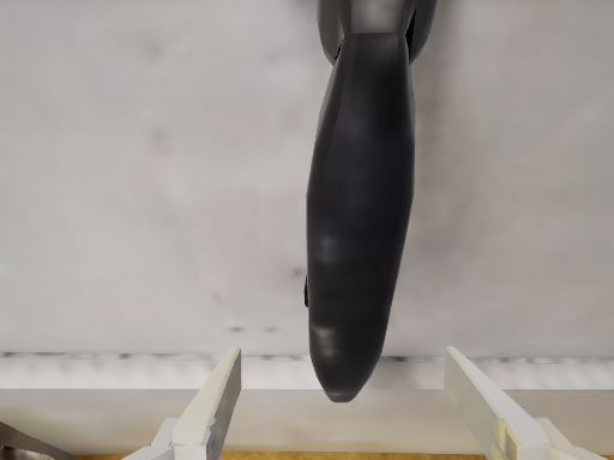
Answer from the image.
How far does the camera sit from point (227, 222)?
~0.222 m

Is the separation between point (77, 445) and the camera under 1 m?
yes

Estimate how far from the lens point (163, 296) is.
~0.278 m

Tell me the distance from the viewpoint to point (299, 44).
~0.151 m

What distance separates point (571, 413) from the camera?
~0.390 m

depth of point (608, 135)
~0.180 m

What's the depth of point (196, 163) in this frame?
~0.192 m

